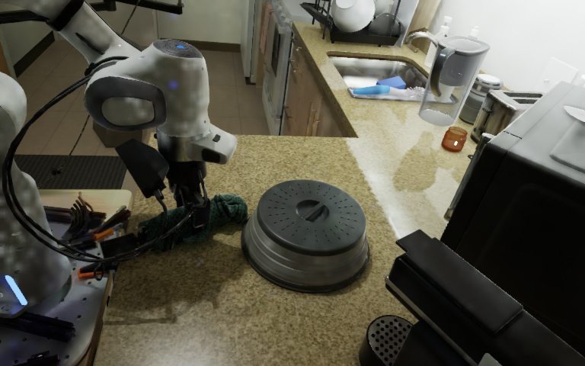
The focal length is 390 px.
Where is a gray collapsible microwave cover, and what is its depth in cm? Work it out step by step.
Position in the image: (318, 239)
Edge pixels: (240, 236), (366, 236)
Span in pixels = 366 − 240 = 126 px
True span ≈ 24.4 cm
Distance = focal length × true span / span in pixels = 390 × 24.4 / 126 = 75.5 cm
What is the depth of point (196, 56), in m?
0.577
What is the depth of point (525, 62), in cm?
139.7
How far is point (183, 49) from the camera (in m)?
0.570
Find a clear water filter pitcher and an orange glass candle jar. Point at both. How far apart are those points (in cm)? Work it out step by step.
Clear water filter pitcher: pixel (456, 58), depth ≈ 117.8 cm
Orange glass candle jar: pixel (449, 142), depth ≈ 118.4 cm
Offset in the image plane ≈ 25.1 cm
Depth offset = 118.4 − 117.8 = 0.6 cm
Straight-line distance = √(offset in the image plane² + depth offset²) = √(25.1² + 0.6²) = 25.1 cm
